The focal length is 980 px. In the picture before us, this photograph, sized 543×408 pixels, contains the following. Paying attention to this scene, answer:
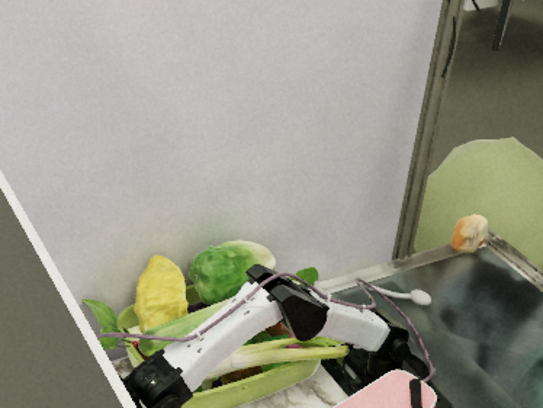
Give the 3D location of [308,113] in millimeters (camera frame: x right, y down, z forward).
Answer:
(68, -165, 1801)

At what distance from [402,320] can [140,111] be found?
2.316 feet

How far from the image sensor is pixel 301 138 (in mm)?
1824

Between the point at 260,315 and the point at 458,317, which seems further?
the point at 458,317

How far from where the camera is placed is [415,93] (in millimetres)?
1924

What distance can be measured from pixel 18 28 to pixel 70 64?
10.4 centimetres

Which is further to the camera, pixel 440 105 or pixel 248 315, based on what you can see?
pixel 440 105

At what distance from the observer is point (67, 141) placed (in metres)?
1.560

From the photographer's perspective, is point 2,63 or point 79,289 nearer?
point 2,63

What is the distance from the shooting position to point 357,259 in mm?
2095

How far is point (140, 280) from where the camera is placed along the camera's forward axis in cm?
173.1

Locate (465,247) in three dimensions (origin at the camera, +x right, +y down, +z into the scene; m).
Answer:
(0.426, 0.096, 2.144)

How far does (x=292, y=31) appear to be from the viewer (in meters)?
1.683

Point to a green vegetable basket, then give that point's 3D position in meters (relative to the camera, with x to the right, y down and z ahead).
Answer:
(260, 386), at (-0.019, 0.319, 1.693)

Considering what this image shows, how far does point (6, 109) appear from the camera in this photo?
1.475m

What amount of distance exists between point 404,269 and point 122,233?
675 millimetres

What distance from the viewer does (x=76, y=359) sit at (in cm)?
47.0

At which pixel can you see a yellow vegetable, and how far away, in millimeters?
(167, 305), 1719 millimeters

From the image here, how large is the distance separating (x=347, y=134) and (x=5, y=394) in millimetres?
1268
